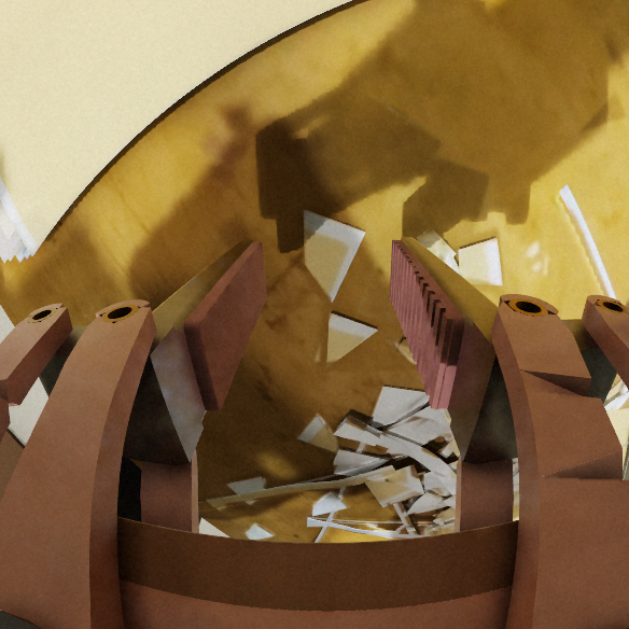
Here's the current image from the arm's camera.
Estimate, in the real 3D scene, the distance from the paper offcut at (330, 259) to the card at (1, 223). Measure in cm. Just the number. 18
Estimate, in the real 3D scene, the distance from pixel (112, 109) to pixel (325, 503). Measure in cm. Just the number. 25
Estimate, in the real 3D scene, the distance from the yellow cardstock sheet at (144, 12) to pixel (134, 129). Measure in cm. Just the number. 5
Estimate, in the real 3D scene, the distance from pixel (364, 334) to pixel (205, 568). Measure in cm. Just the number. 13
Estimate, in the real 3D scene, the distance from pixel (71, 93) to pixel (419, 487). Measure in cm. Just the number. 27
